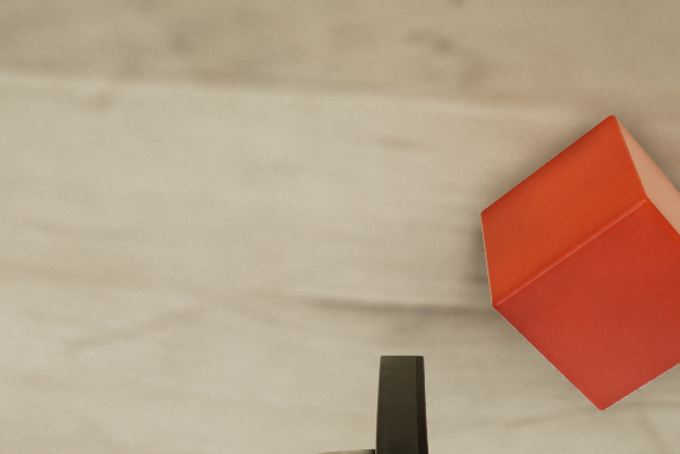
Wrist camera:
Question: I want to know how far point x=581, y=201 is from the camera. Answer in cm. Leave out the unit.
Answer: 16.4

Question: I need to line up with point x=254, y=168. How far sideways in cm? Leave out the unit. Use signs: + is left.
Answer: +5.8

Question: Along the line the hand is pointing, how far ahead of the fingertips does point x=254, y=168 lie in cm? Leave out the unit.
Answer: 2.6

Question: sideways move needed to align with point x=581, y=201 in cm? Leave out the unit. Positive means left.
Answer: +0.4

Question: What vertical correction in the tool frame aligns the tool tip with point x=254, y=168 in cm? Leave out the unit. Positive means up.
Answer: +3.2

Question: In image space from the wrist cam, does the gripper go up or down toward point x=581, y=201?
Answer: up

